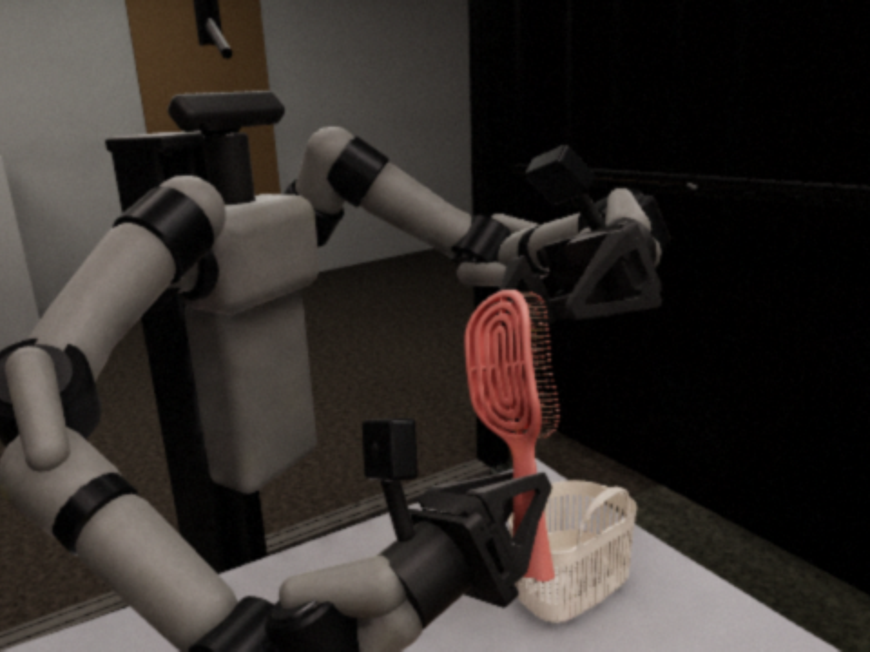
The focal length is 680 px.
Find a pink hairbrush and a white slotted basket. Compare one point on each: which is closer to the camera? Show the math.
Pink hairbrush: pixel (499, 368), depth ~ 53.5 cm
White slotted basket: pixel (580, 555), depth ~ 74.8 cm
Compare the depths: 53.5 < 74.8
Closer to the camera: pink hairbrush
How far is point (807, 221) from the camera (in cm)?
157.5
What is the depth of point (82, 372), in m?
0.575
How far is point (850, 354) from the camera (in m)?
1.558
